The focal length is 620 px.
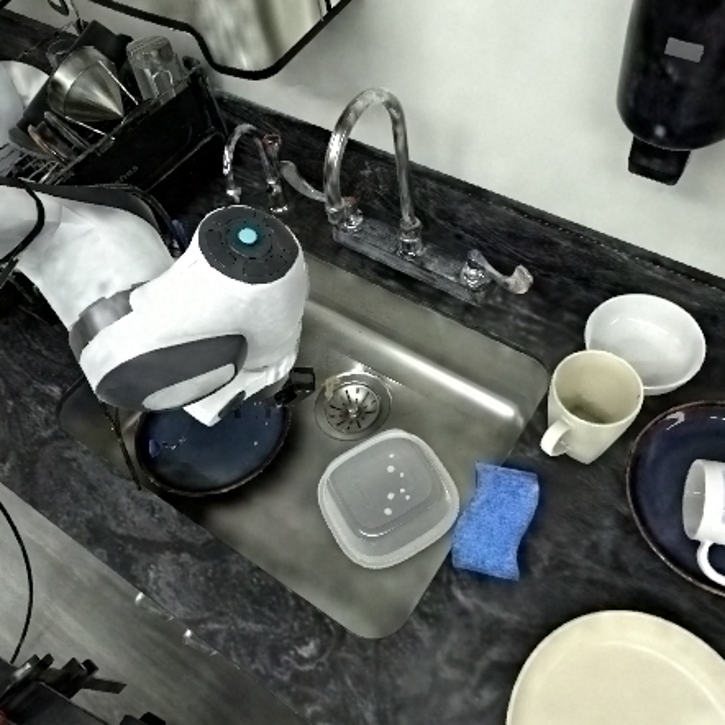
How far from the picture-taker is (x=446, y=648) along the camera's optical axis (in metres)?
0.60

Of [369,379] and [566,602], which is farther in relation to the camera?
[369,379]

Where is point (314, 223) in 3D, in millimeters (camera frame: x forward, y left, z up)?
(960, 70, 210)

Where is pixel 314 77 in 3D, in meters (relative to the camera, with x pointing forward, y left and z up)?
(0.858, 0.063, 0.385)

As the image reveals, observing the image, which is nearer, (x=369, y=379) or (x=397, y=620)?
(x=397, y=620)

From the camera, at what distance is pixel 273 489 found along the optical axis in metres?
0.89

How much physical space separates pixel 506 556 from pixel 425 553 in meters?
0.20

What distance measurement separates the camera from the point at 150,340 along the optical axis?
0.45 meters

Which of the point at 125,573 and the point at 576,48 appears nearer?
the point at 576,48

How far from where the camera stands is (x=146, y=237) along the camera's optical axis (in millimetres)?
493

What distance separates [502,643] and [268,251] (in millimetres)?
435

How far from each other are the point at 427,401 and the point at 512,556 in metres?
0.34

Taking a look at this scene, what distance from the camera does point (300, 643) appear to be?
24.79 inches

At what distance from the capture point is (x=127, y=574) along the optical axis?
27.45 inches

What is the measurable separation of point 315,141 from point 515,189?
0.32m

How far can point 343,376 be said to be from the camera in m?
0.98

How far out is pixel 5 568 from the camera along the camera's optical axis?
1.66m

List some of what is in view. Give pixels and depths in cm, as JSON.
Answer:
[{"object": "clear plastic container", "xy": [404, 512], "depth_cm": 77.8}, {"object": "white mug", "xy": [724, 499], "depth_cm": 55.7}, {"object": "cream mug", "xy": [599, 392], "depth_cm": 68.5}]
